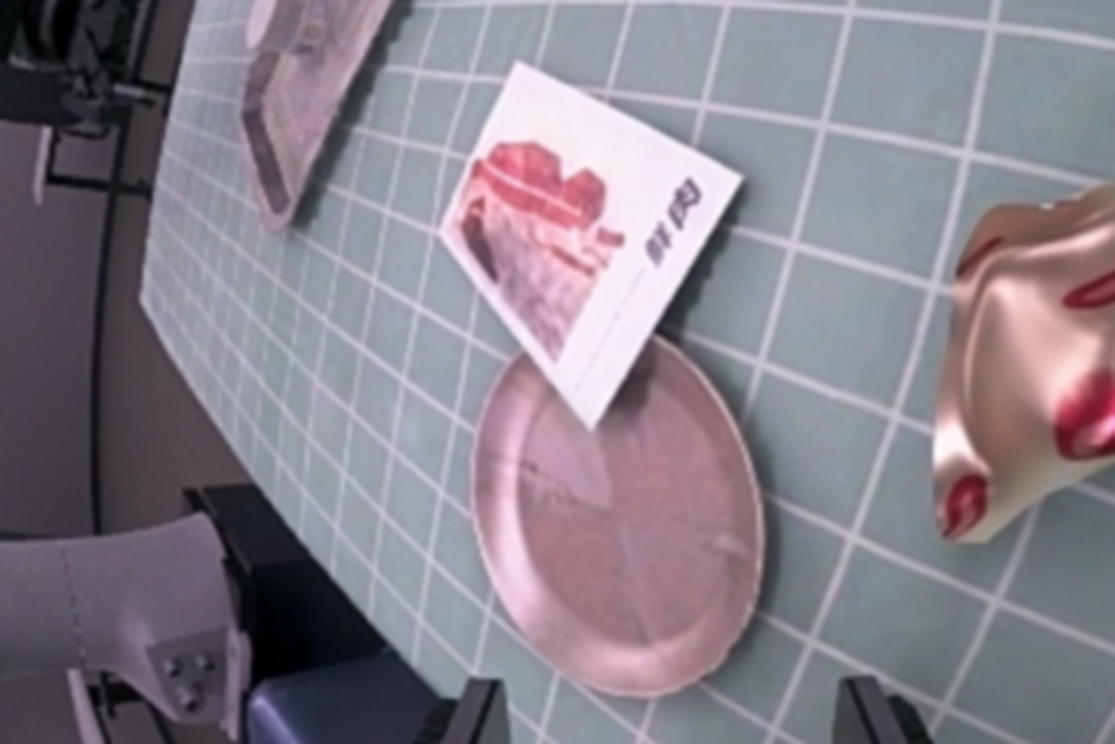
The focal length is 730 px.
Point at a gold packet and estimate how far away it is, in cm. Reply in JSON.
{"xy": [1048, 290], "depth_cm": 11.8}
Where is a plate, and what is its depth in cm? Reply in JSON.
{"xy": [645, 501], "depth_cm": 24.7}
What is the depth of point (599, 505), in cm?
26.0
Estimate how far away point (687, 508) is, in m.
0.236
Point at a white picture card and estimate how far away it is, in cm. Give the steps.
Location: (564, 216)
Edge pixels: (510, 328), (631, 117)
Size in the image = √((631 - 510)² + (328 - 117)²) = 243 px
Real size ≈ 9.2 cm
Distance from the camera = focal length · real size / size in the image = 730 · 9.2 / 243 = 27.6 cm
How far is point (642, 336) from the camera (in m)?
0.235
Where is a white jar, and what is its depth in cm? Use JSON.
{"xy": [294, 40], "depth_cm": 42.0}
